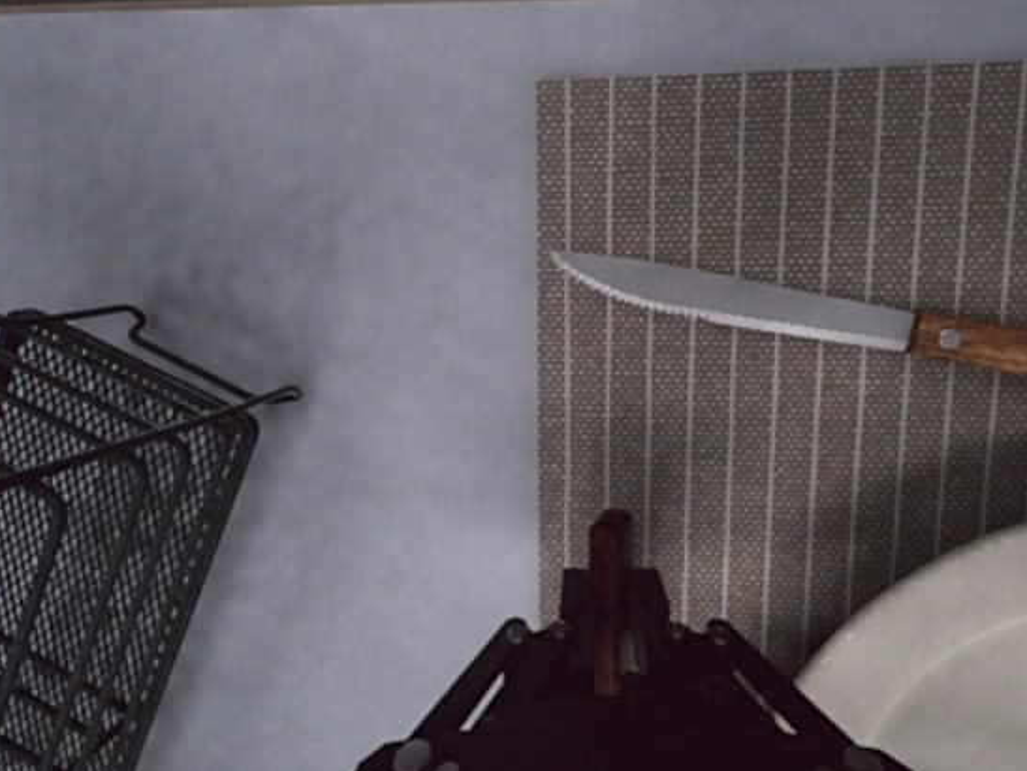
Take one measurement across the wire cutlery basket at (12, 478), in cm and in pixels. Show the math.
Real size ≈ 14.0 cm
Edge pixels: (141, 308), (141, 757)
Apparent size = 757 − 308 = 449 px
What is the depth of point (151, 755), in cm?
18.3
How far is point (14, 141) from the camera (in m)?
0.162
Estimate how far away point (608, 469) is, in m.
0.155
